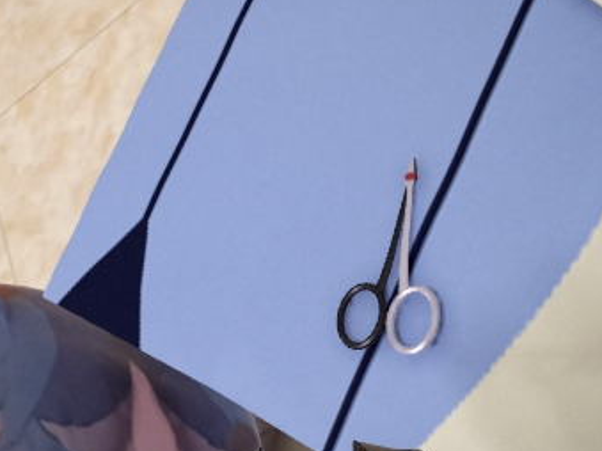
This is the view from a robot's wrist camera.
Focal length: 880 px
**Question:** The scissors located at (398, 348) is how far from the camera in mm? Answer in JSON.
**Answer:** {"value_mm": 313}

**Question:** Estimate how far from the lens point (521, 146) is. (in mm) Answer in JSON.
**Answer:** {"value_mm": 319}

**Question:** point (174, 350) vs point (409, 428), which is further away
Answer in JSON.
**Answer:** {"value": "point (174, 350)"}

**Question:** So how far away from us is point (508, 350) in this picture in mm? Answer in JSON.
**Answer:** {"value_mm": 297}

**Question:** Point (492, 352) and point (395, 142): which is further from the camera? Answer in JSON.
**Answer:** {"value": "point (395, 142)"}

